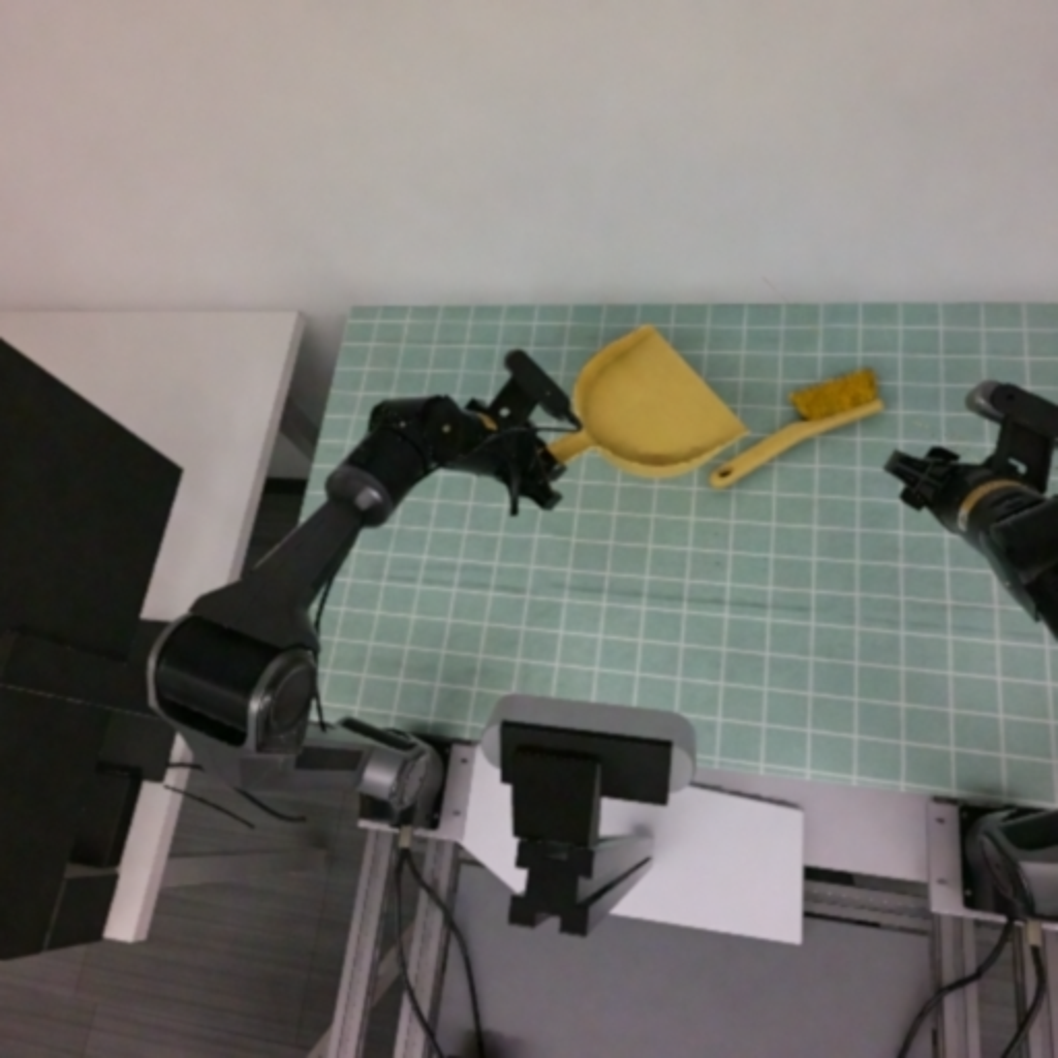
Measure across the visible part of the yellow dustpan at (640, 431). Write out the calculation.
True size ≈ 17.1 cm
Edges: (582, 368), (681, 475)
Size in the image = sqrt((681 - 582)^2 + (475 - 368)^2) = 146 px
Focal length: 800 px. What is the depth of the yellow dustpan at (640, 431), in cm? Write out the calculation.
Depth = focal length * true size / size in the image = 800 * 17.1 / 146 = 93.7 cm
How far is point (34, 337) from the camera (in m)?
1.282
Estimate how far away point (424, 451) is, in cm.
64.3
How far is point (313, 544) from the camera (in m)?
0.567
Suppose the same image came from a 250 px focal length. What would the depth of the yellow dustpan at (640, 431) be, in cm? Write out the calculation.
Depth = focal length * true size / size in the image = 250 * 17.1 / 146 = 29.3 cm
